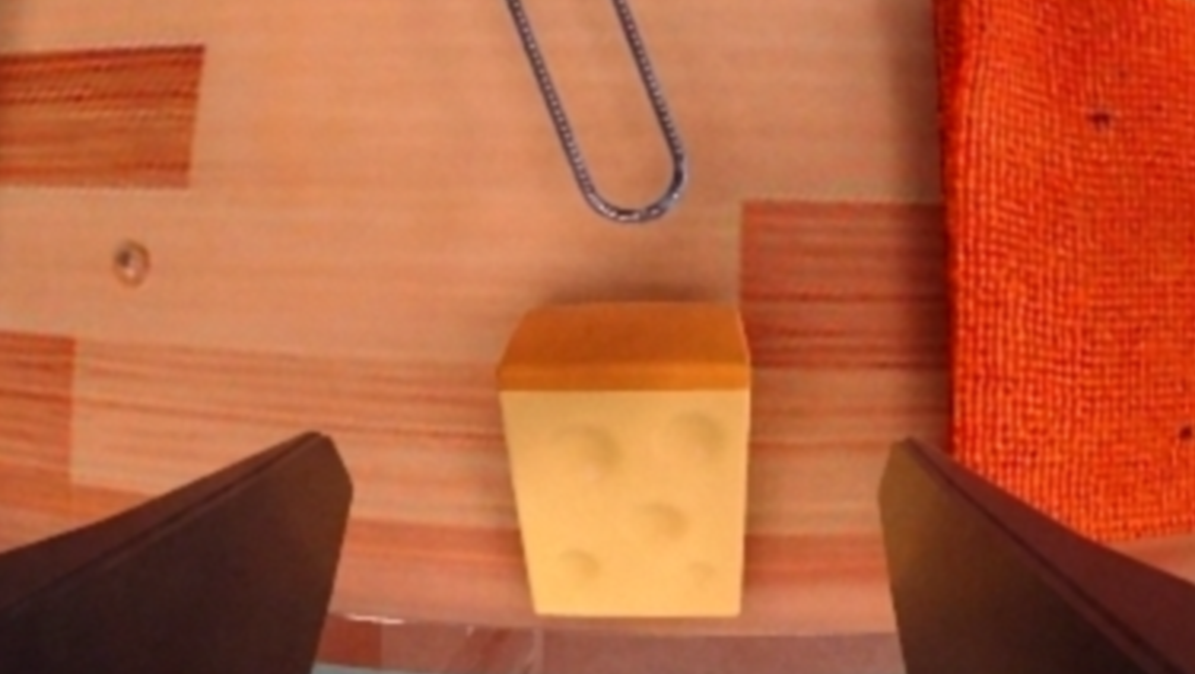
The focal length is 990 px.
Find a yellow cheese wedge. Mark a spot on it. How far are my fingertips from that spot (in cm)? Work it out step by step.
Where the fingertips would meet: pixel (608, 466), depth ≈ 10.7 cm
Yellow cheese wedge: pixel (643, 392), depth ≈ 14.6 cm
Ahead = object depth - fingertip depth = 14.6 - 10.7 = 3.9 cm
Right of the fingertips ≈ 0.3 cm
Down from the fingertips ≈ -0.1 cm
Straight-line distance = sqrt(ahead^2 + right^2 + down^2) = sqrt(3.9^2 + 0.3^2 + (-0.1)^2) = 3.9 cm
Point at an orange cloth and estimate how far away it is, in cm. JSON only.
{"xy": [1158, 383], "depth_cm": 17.2}
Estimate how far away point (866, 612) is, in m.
0.172
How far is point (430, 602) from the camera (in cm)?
17.2
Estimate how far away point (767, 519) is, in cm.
17.5
